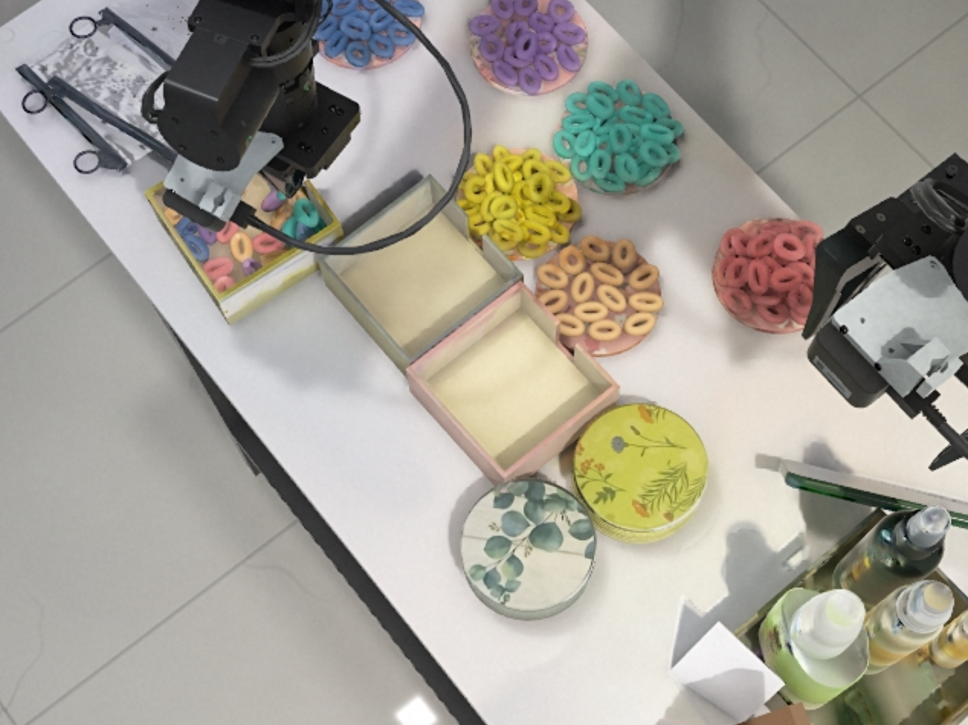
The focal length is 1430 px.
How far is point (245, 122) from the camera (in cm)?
87.3
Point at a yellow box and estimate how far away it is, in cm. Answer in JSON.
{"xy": [271, 280], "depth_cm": 113.9}
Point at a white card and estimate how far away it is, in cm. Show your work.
Location: (741, 672)
Edge pixels: (694, 647), (760, 708)
Size in pixels = √((760 - 694)² + (708 - 647)²) = 90 px
True size ≈ 6.3 cm
Distance from the camera = focal length · true size / size in pixels = 1430 · 6.3 / 90 = 100.1 cm
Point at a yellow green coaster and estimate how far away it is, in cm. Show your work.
Location: (652, 486)
Edge pixels: (572, 467), (708, 467)
Size in pixels = 708 - 572 = 136 px
True size ≈ 10.1 cm
Distance from the camera = focal length · true size / size in pixels = 1430 · 10.1 / 136 = 106.2 cm
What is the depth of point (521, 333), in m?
1.14
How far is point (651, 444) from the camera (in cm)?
107.6
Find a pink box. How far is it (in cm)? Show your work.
Location: (513, 386)
Edge pixels: (462, 325), (564, 448)
Size in pixels = √((564 - 462)² + (448 - 325)²) = 160 px
True size ≈ 12.3 cm
Distance from the camera = focal length · true size / size in pixels = 1430 · 12.3 / 160 = 109.9 cm
